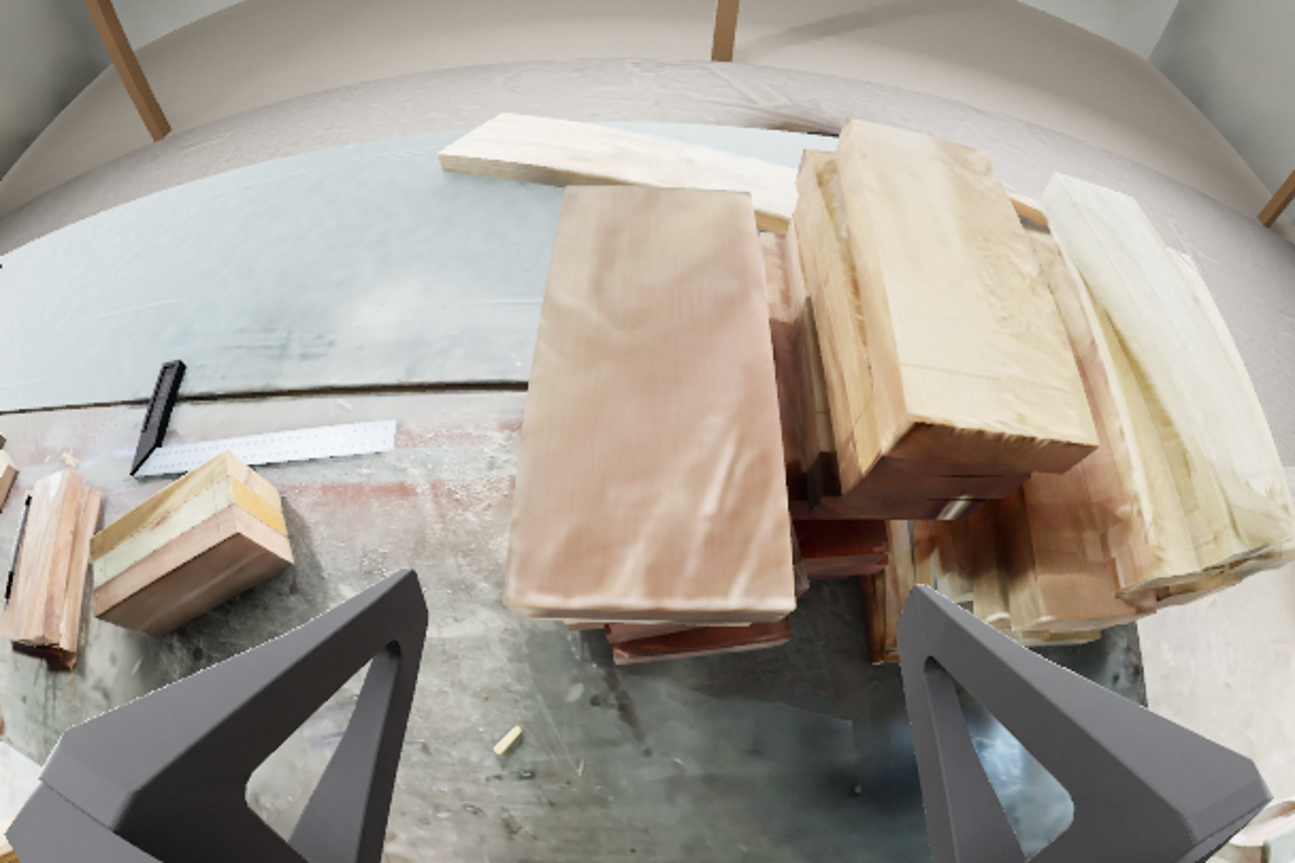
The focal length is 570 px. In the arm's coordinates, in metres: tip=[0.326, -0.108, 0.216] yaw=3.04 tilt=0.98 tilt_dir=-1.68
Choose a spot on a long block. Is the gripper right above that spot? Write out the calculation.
Long block: at (1240, 506)
Spot straight below the gripper: (652, 686)
Error right in the picture ≈ 0.277 m
Error up in the picture ≈ 0.042 m
Picture right, in the arm's axes = (cos(yaw), sin(yaw)) = (cos(3.04), sin(3.04)) = (-0.995, 0.101)
Picture up, in the arm's axes = (-sin(yaw), cos(yaw)) = (-0.101, -0.995)
Move = error right × picture right + error up × picture up = 0.277 × (-0.995, 0.101) + 0.042 × (-0.101, -0.995) = (-0.280, -0.014) m
Goal = tip + move = (0.326, -0.108) + (-0.280, -0.014) = (0.046, -0.122) m
Distance to move = √((-0.280)² + (-0.014)²) = 0.280 m
Lined up (within 0.02 m)? 0.280 ≥ 0.02, so no
